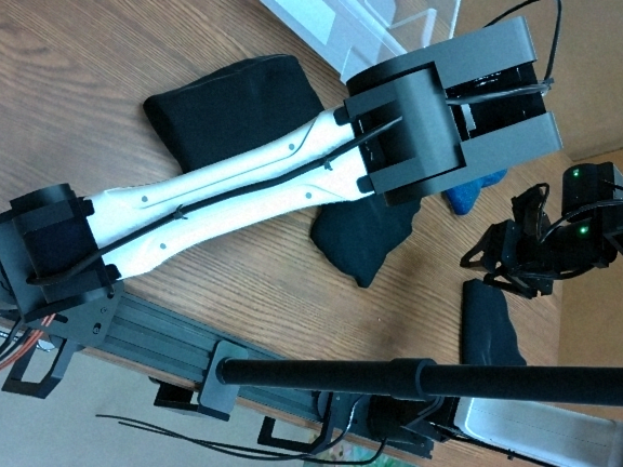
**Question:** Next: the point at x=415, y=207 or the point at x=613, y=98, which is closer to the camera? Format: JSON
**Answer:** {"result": "point at x=415, y=207"}

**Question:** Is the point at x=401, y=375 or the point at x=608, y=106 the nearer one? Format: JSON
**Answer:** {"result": "point at x=401, y=375"}

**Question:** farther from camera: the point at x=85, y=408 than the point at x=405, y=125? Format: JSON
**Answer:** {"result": true}

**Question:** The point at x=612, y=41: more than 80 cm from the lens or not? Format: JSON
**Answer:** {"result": true}

